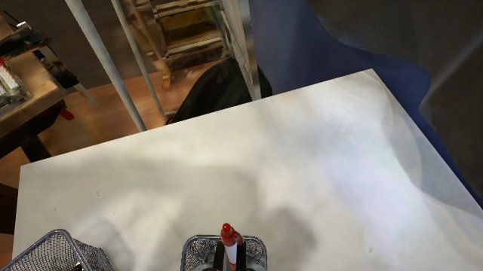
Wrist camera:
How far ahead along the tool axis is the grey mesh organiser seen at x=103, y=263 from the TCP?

Approximately 6.1 inches

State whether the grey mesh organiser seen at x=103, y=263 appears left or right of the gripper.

Left

